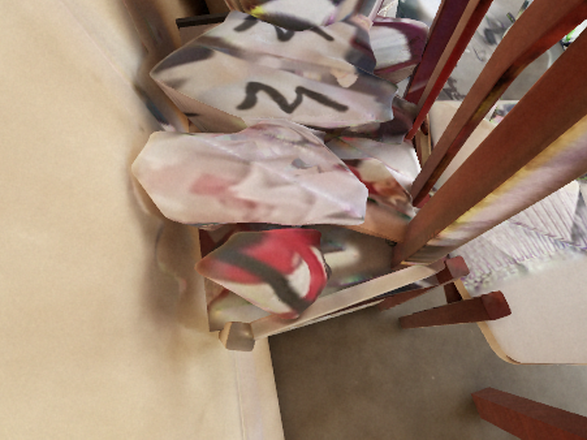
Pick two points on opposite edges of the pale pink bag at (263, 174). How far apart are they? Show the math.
Real size ~ 22.5 cm
Opposite edges: (140, 183), (349, 169)
Size in pixels = sqrt((349 - 140)**2 + (183 - 169)**2) = 209 px
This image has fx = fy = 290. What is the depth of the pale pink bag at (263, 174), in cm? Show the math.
Depth = focal length * real size / size in pixels = 290 * 22.5 / 209 = 31.2 cm
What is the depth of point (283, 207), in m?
0.30
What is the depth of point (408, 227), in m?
0.35
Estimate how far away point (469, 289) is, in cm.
44.7
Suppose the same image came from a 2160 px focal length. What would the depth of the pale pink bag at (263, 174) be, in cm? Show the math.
Depth = focal length * real size / size in pixels = 2160 * 22.5 / 209 = 232.5 cm
